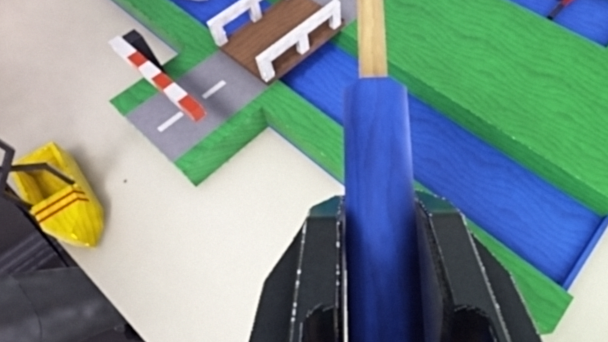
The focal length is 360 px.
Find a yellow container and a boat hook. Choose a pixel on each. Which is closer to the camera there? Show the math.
Yellow container: at (49, 178), depth ≈ 26.6 cm
Boat hook: at (386, 297), depth ≈ 7.9 cm
Comparison: 7.9 < 26.6
Closer: boat hook
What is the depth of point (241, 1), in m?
0.28
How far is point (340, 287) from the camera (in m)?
0.06
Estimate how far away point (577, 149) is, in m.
0.24
